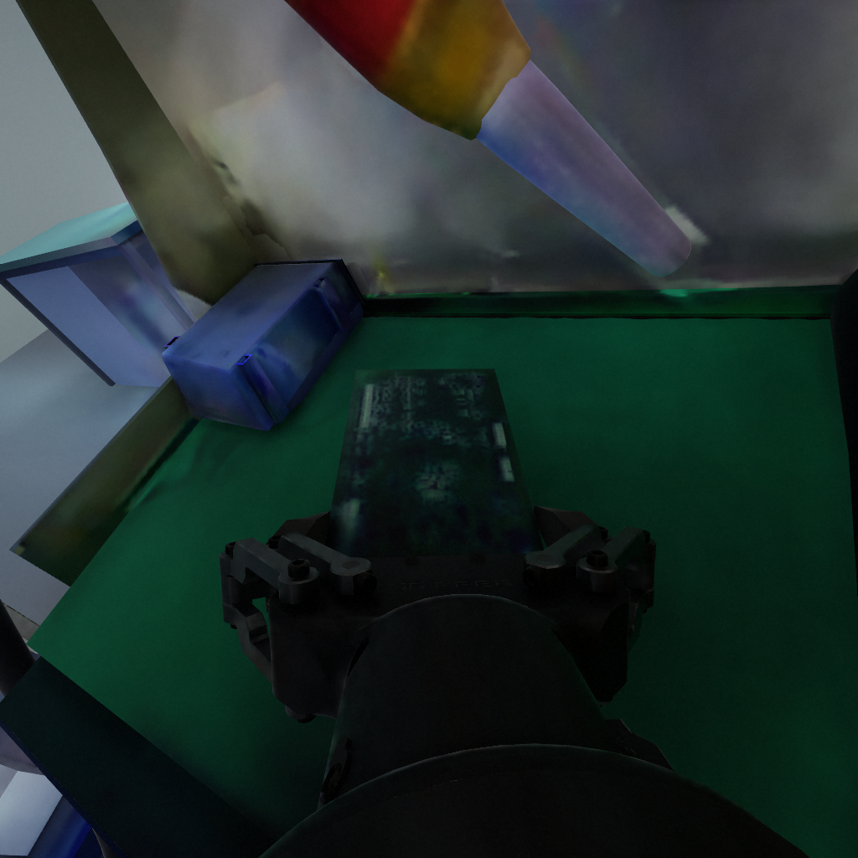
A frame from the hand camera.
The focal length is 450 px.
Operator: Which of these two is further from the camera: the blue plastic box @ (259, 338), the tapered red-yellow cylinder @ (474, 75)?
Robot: the blue plastic box
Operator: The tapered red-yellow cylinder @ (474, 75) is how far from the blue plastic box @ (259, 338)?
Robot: around 29.1 centimeters
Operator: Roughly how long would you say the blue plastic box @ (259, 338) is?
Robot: around 23.2 centimeters
